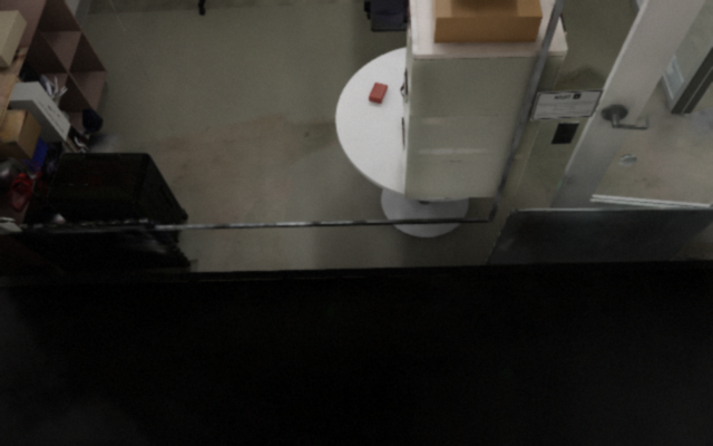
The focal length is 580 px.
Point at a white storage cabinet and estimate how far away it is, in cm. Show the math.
Location: (471, 115)
Edges: (403, 101), (513, 135)
Apparent size = sqrt((513 - 403)^2 + (135 - 101)^2) = 115 px
True size: about 41.7 cm
Distance = focal length * true size / apparent size = 580 * 41.7 / 115 = 210.3 cm
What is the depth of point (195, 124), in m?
3.70
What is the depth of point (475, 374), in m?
2.84
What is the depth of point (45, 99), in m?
2.89
